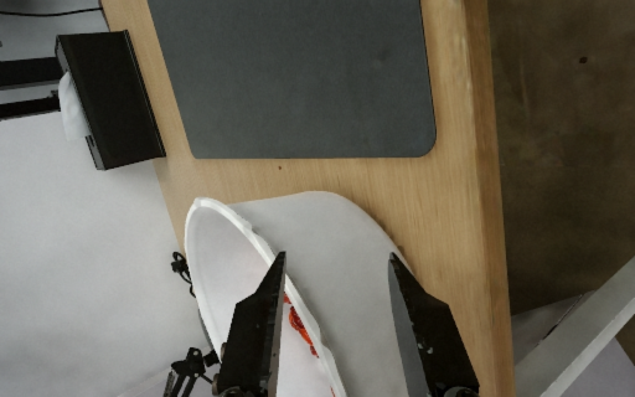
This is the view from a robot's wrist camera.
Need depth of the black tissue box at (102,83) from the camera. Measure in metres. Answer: 0.568 m
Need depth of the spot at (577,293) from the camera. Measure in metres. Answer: 0.899 m
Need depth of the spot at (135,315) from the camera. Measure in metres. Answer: 0.747 m
